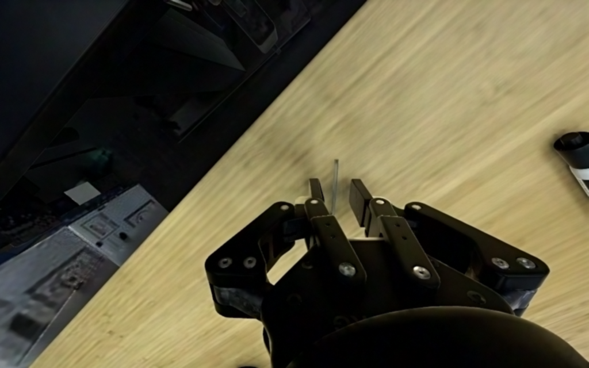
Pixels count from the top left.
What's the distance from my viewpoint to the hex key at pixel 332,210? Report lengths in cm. 19.0cm
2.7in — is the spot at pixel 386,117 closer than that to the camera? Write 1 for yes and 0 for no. 0
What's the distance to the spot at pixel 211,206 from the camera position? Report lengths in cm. 19.4cm
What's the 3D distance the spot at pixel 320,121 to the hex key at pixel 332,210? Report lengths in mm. 79mm
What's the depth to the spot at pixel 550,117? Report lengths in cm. 15.7cm
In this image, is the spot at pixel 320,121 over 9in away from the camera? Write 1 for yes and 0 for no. 0
